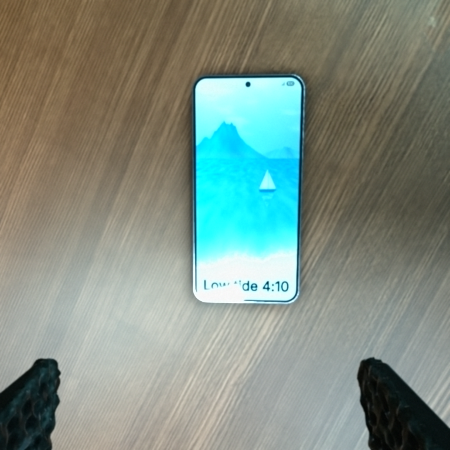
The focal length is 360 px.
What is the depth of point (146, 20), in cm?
23.3
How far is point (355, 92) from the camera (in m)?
0.235
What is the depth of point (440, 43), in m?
0.230
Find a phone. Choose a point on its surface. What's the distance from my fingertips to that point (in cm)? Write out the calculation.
Where the fingertips would meet: pixel (210, 373), depth ≈ 10.7 cm
Phone: pixel (251, 136), depth ≈ 23.1 cm
Ahead = object depth − fingertip depth = 23.1 − 10.7 = 12.4 cm
Right of the fingertips ≈ 2.1 cm
Down from the fingertips ≈ -10.0 cm
Total distance = √(ahead² + right² + down²) = √(12.4² + 2.1² + (-10.0)²) = 16.1 cm
